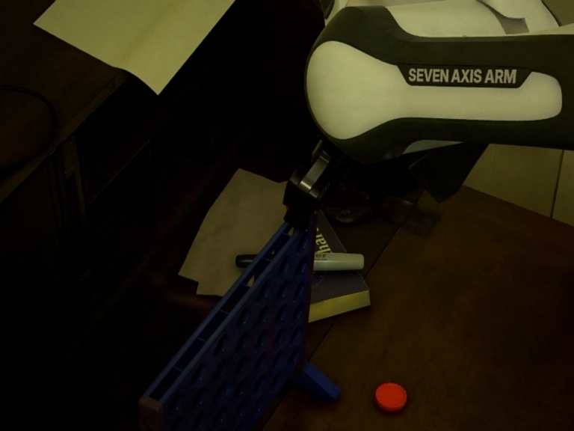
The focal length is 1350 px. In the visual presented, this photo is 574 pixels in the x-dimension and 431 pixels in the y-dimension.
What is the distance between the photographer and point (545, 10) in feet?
2.936

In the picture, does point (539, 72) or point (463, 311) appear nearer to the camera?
point (539, 72)

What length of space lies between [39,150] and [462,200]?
0.554 metres

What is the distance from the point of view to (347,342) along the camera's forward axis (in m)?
1.410

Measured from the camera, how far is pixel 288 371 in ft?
4.288

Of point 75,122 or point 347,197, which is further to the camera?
point 347,197

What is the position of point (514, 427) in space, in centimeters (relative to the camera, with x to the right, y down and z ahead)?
(22.6, 21.0, 134.1)

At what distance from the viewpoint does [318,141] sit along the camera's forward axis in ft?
3.529

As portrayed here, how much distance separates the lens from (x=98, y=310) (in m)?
1.435

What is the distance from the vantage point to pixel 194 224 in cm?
154.2

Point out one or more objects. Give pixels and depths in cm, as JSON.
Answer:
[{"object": "marker", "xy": [339, 262], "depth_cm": 143.4}, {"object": "orange disc", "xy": [383, 395], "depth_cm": 135.4}, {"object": "black cable", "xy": [40, 150], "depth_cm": 122.5}, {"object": "blue rack", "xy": [255, 330], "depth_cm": 116.9}]

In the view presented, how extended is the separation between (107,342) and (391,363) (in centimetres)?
29.5

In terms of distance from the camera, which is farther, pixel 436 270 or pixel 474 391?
pixel 436 270

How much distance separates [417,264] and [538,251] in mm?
141

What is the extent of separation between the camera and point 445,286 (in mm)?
1474

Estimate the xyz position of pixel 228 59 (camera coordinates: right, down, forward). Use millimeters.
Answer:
(-72, -192, 1663)

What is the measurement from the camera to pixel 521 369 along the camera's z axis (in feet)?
4.577

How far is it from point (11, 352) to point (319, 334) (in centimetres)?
31.9
